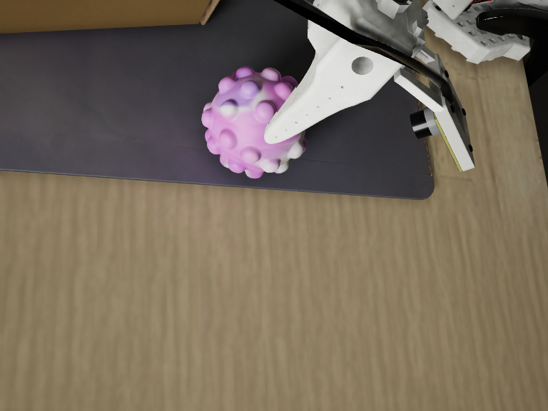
Is it point (x=416, y=193) or point (x=117, y=330) that's closer to the camera? I'd say point (x=117, y=330).
If I'm looking through this camera, how far away is point (x=300, y=272) in mm? It's about 488 mm away.
How far away does point (x=169, y=132) sit from the point where this was shot in mm? 489 mm, roughly.
How far is point (x=419, y=183) from me, looking through this camera in mm? I'd estimate 544 mm.
Roughly how far is point (x=117, y=330) from point (x=478, y=367) in the actual scene in mm? Straight line: 229 mm.
